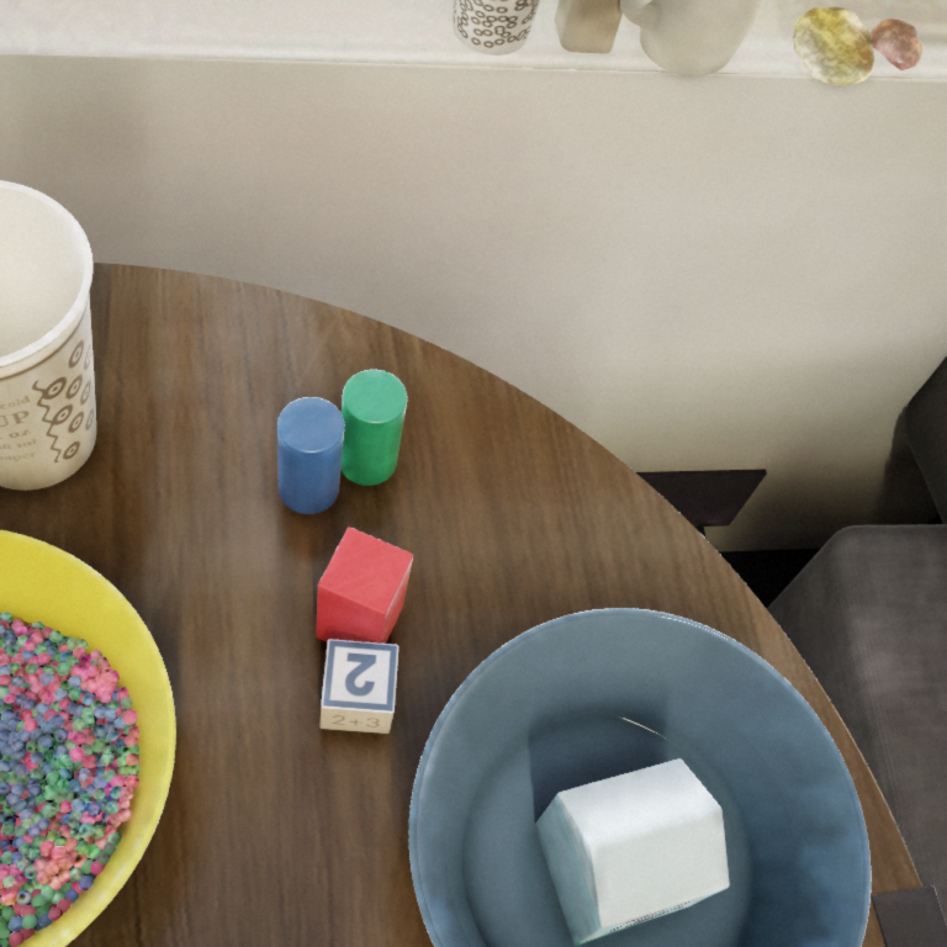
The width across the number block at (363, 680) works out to 3 cm.
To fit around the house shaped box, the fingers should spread 5 cm.
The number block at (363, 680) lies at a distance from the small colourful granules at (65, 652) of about 12 cm.
